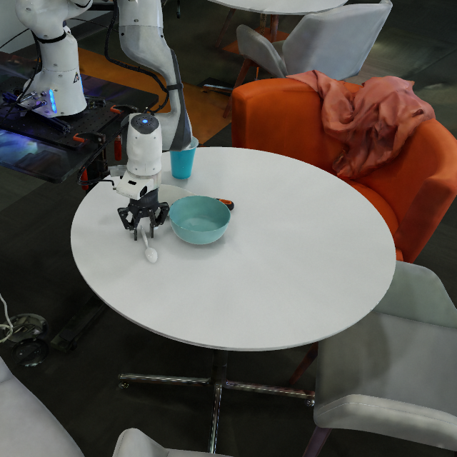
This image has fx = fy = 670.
For a two-finger grasp, how wide is the teal bowl?
=> Roughly 0.6 feet
How far apart, point to point, are the grey chair at (324, 36) and the blue cup at (179, 163)?
=> Roughly 5.1 feet
Give the depth of the teal bowl relative to the camera.
=> Roughly 6.2 feet
Depth to the grey chair at (324, 36), please.
=> Roughly 10.7 feet
I'd like the distance from the camera to the white plastic spoon.
=> Roughly 5.8 feet
